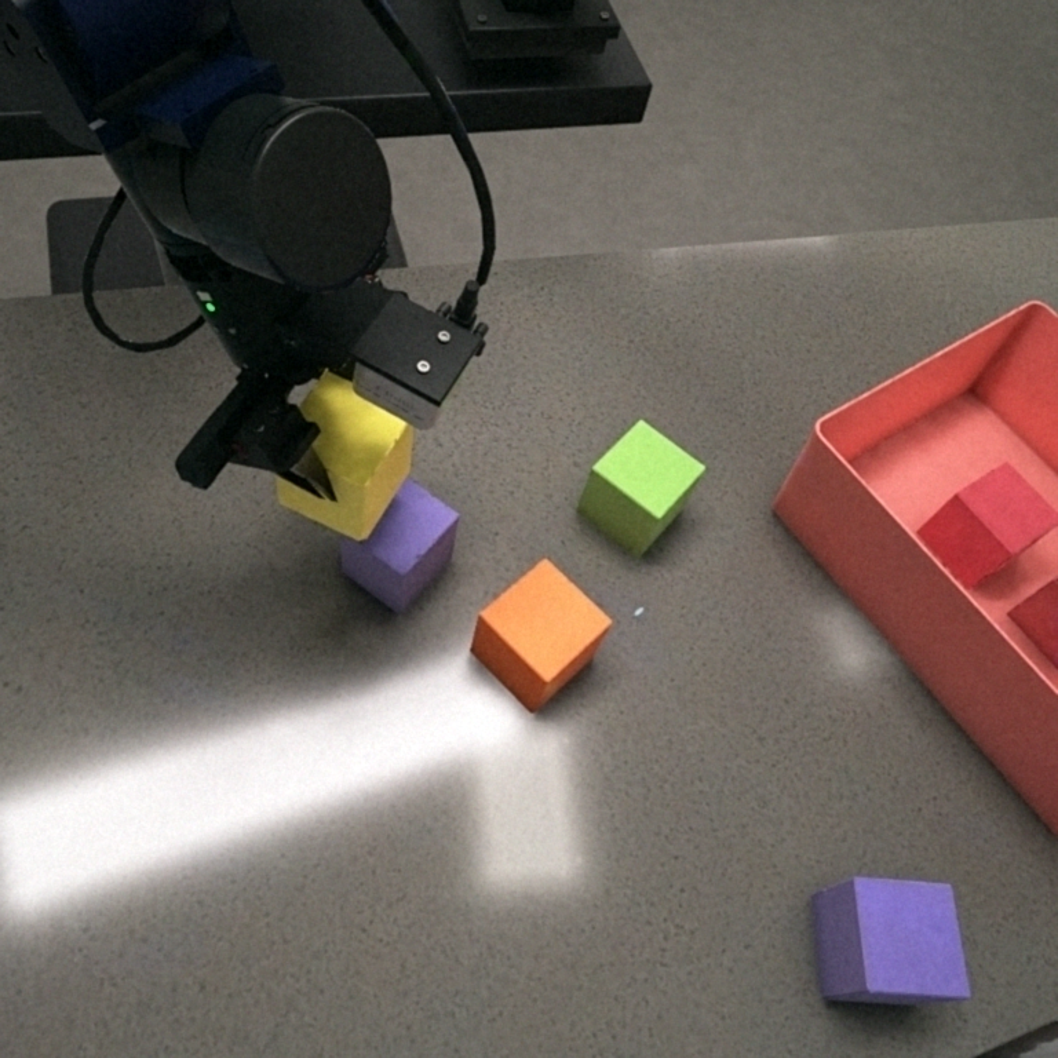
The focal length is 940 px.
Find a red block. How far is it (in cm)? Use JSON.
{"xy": [973, 535], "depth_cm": 64.5}
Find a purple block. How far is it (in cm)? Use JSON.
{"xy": [852, 922], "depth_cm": 49.8}
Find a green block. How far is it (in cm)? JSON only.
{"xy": [631, 518], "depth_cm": 61.8}
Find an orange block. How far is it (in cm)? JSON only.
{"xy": [550, 619], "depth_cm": 55.0}
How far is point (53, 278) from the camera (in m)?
1.337
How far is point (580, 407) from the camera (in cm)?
70.5
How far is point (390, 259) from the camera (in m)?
1.441
